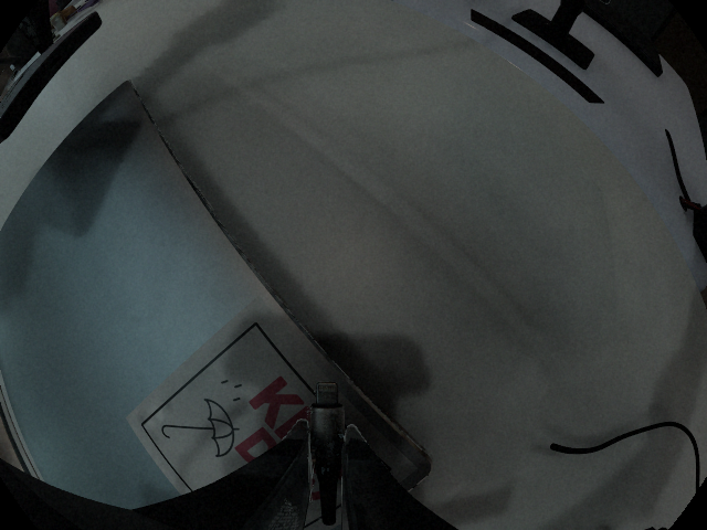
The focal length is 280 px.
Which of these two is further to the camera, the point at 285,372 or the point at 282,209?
the point at 282,209

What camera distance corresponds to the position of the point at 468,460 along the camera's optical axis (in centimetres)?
10.5

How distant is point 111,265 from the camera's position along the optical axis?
10.4cm

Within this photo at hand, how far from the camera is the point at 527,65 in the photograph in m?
0.19

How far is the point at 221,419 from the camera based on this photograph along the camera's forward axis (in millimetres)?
89

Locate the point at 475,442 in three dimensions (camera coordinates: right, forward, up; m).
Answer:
(0.058, 0.107, -0.084)

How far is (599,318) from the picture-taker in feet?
0.40

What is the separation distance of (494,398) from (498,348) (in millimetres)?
24

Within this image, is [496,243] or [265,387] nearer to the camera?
[265,387]

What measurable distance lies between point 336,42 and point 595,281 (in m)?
0.25

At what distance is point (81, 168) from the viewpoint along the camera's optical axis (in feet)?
0.39

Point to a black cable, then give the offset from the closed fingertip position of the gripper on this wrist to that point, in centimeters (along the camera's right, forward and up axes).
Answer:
[609,443], offset (15.8, 1.7, -4.9)

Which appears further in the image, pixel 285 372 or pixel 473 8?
pixel 473 8

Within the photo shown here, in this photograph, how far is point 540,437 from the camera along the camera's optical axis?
0.11m

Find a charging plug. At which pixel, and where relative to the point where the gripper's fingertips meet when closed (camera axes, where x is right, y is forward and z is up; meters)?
(328, 434), offset (0.001, -0.004, 0.007)

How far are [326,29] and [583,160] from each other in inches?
9.10

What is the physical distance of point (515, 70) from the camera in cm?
17.6

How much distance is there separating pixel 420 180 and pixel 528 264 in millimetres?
73

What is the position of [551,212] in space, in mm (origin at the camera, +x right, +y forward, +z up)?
(119, 139, 31)
